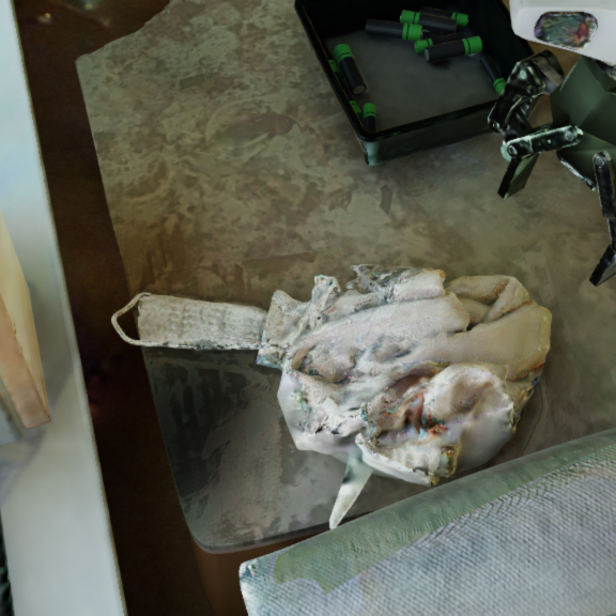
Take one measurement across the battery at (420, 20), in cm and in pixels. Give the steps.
Actual span ≈ 5.0 cm
Edge pixels: (400, 17), (455, 27)
Span in the image = √((455 - 400)² + (27 - 17)²) = 56 px
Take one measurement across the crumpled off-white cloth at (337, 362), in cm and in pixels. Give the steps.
Actual span ≈ 16.5 cm
Edge pixels: (326, 275), (355, 501)
Span in the image = √((355 - 326)² + (501 - 275)²) = 228 px
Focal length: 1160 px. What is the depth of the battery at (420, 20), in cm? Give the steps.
Distance = focal length × actual span / span in the image = 1160 × 5.0 / 56 = 103.6 cm
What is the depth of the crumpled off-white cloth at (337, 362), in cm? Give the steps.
Distance = focal length × actual span / span in the image = 1160 × 16.5 / 228 = 83.9 cm
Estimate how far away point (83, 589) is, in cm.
83.8
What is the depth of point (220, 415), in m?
0.85
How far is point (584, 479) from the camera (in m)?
0.69
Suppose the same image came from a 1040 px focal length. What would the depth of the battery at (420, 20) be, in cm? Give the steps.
Distance = focal length × actual span / span in the image = 1040 × 5.0 / 56 = 92.9 cm
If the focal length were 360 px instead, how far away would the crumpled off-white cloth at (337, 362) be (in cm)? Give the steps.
Distance = focal length × actual span / span in the image = 360 × 16.5 / 228 = 26.1 cm
